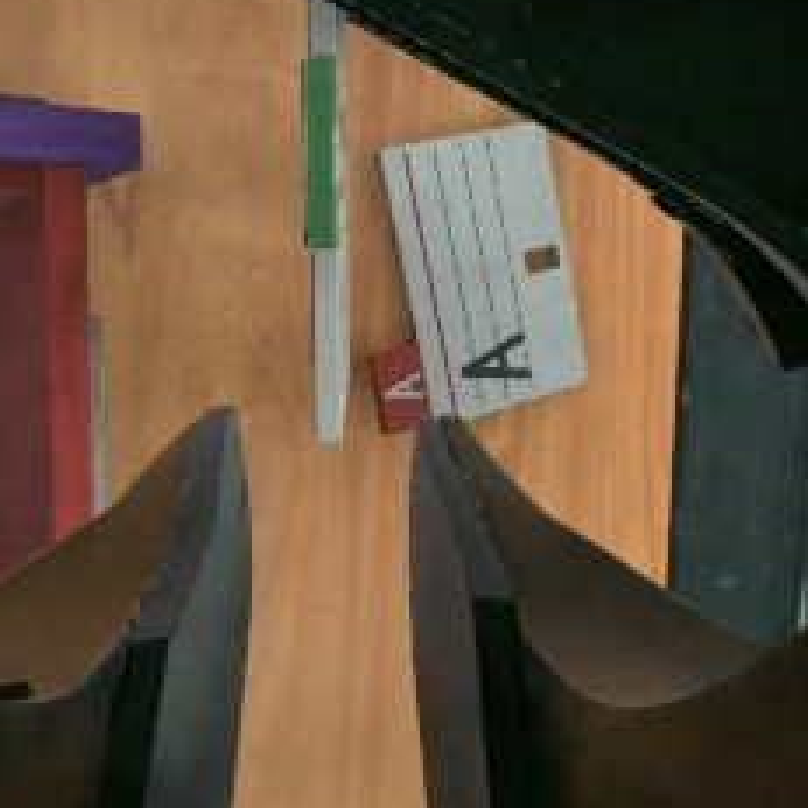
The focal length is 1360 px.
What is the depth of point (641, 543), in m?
0.472
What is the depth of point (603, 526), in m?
0.462
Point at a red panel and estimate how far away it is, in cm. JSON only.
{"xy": [50, 323], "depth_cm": 25.0}
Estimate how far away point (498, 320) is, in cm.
42.6
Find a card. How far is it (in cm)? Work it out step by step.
Pixel: (456, 267)
Endpoints: (437, 140), (484, 412)
Size in pixels = sqrt((484 - 437)^2 + (412 - 140)^2) = 276 px
Real size ≈ 8.4 cm
Depth = focal length * real size / size in pixels = 1360 * 8.4 / 276 = 41.4 cm
